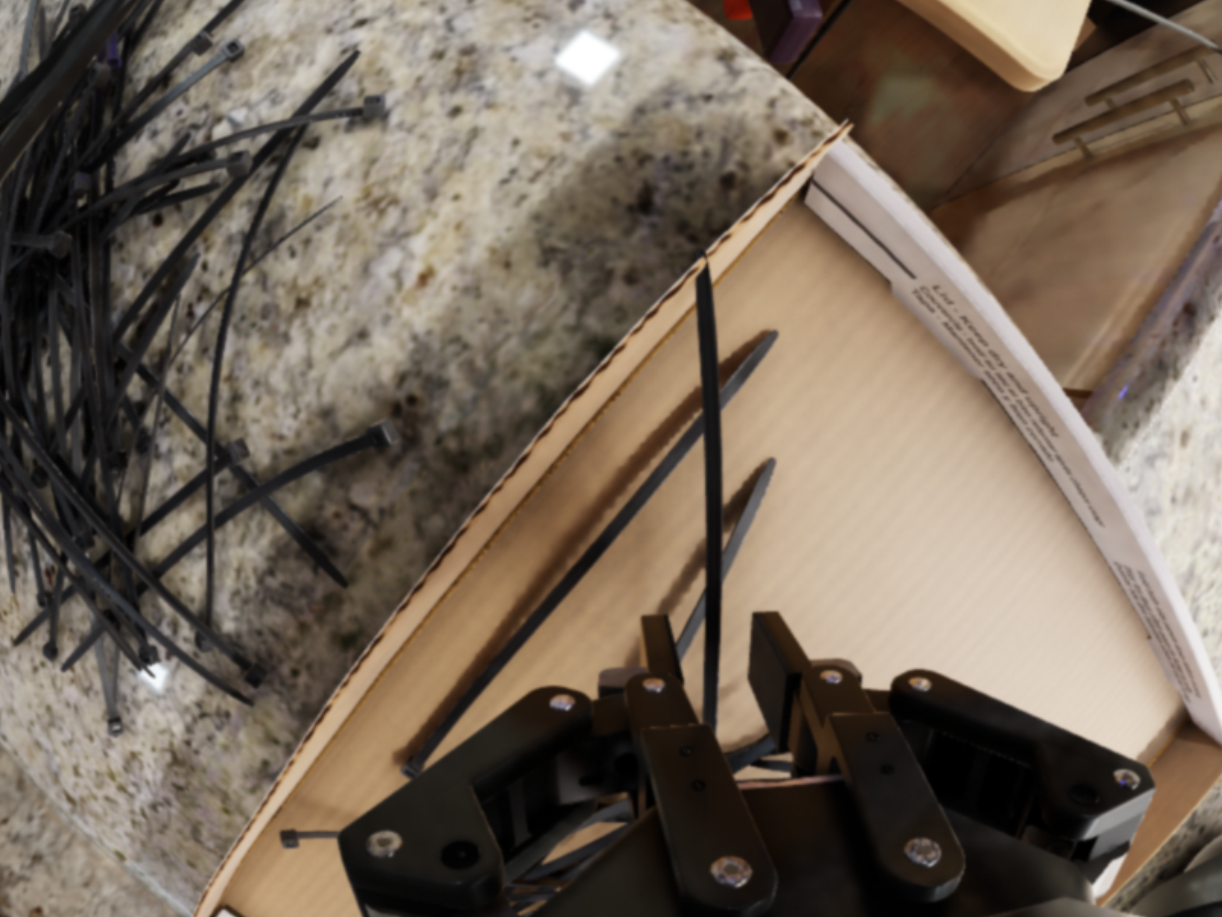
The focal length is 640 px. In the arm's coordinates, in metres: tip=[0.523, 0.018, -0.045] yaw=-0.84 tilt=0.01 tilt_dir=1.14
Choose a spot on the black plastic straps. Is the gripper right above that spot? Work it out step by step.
Black plastic straps: pixel (40, 225)
Going straight down, the gripper lands at: (708, 642)
Error right in the picture ~ -0.227 m
Error up in the picture ~ 0.146 m
Picture right, in the arm's axes = (cos(yaw), sin(yaw)) = (cos(-0.84), sin(-0.84)) = (0.667, -0.745)
Picture up, in the arm's axes = (-sin(yaw), cos(yaw)) = (0.745, 0.667)
Move = error right * picture right + error up * picture up = -0.227 * (0.667, -0.745) + 0.146 * (0.745, 0.667) = (-0.043, 0.266) m
Goal = tip + move = (0.523, 0.018) + (-0.043, 0.266) = (0.480, 0.284) m
Length of the move = sqrt((-0.043)**2 + 0.266**2) = 0.269 m
Lined up (within 0.02 m)? 0.269 >= 0.02, so no
